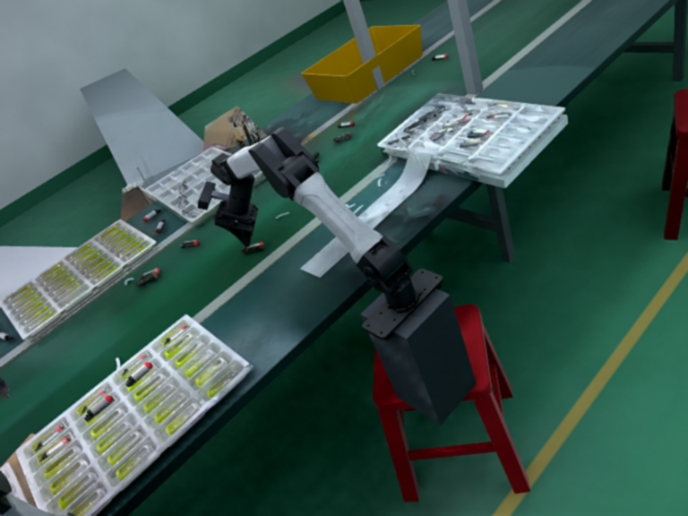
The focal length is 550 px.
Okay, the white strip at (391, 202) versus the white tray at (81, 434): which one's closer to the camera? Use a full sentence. Comparing the white strip at (391, 202) with the white tray at (81, 434), the nearer to the camera is the white tray.
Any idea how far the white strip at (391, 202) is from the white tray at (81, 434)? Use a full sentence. The distance from the white strip at (391, 202) to the white tray at (81, 434) is 0.92 m.
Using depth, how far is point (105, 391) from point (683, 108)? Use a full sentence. The actual distance between point (105, 391) and point (683, 108) is close to 2.02 m.
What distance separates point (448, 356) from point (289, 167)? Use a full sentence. The segment joining point (448, 356) and point (289, 167) has a length of 0.54 m.
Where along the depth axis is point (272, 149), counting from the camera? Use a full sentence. The camera depth at point (272, 149) is 1.16 m.
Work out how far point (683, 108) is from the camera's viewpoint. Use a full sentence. Point (683, 108) has a depth from the camera of 1.90 m.
